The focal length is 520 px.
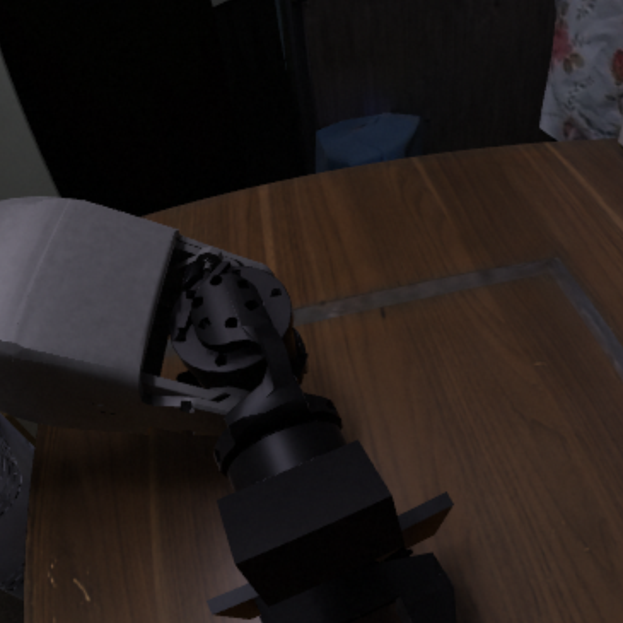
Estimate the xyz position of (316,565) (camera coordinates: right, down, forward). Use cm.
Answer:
(-0.1, 6.5, 12.3)

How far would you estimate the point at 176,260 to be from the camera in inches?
10.83

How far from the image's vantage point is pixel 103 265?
23.3 centimetres

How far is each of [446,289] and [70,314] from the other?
0.297 m

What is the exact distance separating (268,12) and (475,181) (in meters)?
1.209

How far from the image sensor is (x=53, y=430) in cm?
38.5

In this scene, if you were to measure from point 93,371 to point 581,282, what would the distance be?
37.6 centimetres

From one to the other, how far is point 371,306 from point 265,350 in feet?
0.693

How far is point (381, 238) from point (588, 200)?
22.5 centimetres

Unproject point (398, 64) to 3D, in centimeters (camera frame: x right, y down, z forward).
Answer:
(27.2, -88.7, 170.8)

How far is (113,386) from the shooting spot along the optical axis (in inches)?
8.52

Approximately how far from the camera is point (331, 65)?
168.6cm

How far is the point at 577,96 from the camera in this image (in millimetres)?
621

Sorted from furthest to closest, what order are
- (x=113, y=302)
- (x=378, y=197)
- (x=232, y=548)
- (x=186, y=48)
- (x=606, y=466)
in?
(x=186, y=48) > (x=378, y=197) > (x=606, y=466) > (x=113, y=302) > (x=232, y=548)

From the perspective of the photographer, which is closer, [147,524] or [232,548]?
[232,548]

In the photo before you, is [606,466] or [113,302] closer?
[113,302]

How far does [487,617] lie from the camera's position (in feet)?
0.778

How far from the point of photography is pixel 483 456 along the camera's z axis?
1.009ft

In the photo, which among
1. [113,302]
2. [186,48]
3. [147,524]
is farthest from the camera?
[186,48]

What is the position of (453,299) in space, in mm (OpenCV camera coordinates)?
(113, -10, 408)

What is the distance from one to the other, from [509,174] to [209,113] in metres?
1.393

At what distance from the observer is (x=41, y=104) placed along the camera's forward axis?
1516mm
